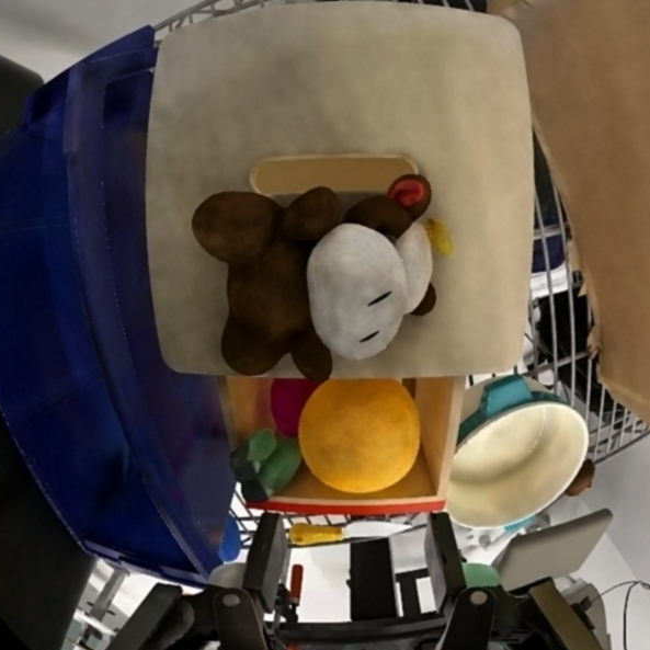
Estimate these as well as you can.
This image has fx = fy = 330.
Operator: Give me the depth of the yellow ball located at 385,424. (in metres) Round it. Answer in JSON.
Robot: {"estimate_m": 0.14}
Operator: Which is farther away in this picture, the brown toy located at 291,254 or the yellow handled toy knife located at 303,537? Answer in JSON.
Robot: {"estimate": "yellow handled toy knife"}
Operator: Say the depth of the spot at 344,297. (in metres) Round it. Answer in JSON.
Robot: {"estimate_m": 0.07}
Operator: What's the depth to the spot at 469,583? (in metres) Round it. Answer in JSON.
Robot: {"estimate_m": 0.07}
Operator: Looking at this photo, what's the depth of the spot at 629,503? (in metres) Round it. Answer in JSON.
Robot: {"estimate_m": 0.72}
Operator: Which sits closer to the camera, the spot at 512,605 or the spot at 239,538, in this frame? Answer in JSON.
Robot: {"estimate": "spot at 512,605"}
